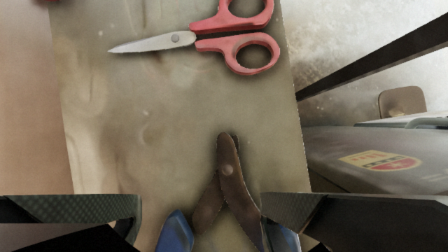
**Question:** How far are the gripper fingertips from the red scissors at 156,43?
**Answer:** 12.2 cm

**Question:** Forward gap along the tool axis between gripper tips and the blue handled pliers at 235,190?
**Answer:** 4.5 cm

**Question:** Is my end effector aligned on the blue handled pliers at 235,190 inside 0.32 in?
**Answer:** No

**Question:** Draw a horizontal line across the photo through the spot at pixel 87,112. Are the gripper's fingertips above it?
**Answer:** No

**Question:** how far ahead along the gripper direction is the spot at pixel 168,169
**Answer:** 5.8 cm

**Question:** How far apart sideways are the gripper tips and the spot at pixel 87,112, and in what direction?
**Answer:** Left: 9.8 cm

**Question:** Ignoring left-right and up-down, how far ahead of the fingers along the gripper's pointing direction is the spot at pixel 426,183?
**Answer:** 16.3 cm

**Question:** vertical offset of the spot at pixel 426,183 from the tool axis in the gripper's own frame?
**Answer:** Down: 3.9 cm

